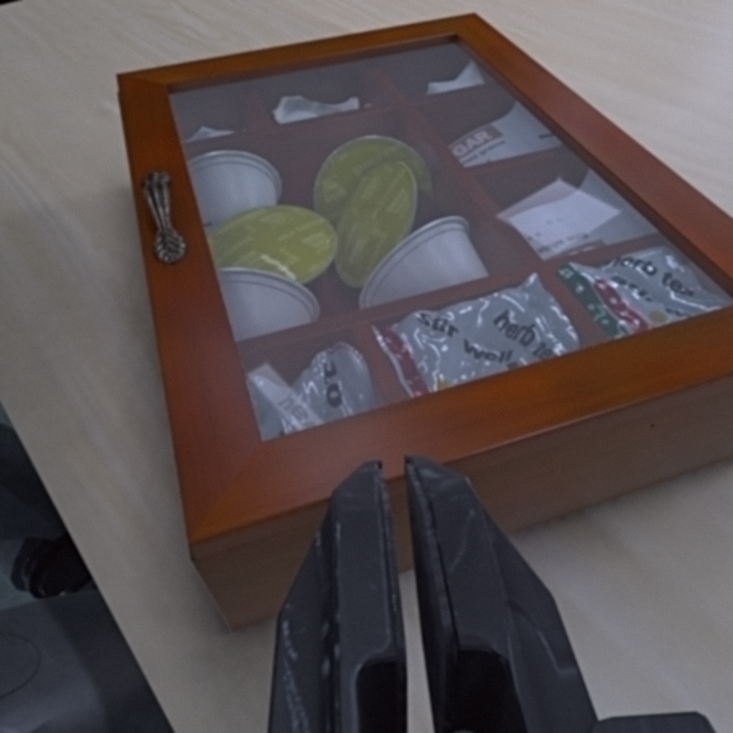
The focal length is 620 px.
Has the spot at [263, 677] got more than 0.09 meters of space between it and the camera?

Yes

Has the spot at [225, 605] got more than 0.087 meters of space between it and the camera?

Yes

Has the spot at [488, 516] got more than 0.04 meters of space between it and the camera?

Yes

